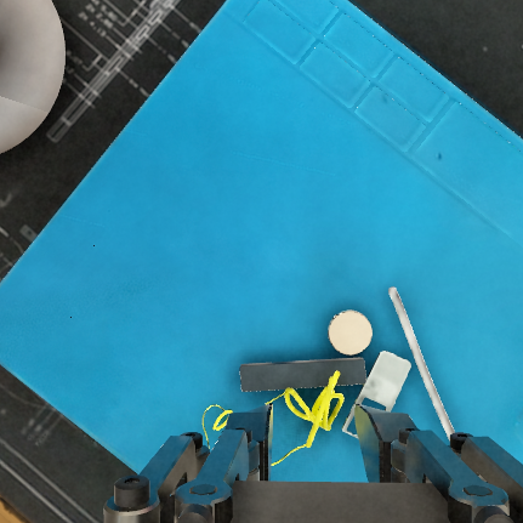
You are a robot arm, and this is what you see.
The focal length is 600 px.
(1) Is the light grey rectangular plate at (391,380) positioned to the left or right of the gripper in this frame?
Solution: Should be right.
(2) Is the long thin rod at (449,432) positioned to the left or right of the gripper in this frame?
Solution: Should be right.
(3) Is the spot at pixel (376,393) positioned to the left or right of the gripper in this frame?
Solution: Should be right.
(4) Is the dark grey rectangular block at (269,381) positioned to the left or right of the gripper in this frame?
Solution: Should be left.
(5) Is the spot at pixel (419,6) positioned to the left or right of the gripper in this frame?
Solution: Should be right.
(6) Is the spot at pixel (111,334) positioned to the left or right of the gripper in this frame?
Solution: Should be left.
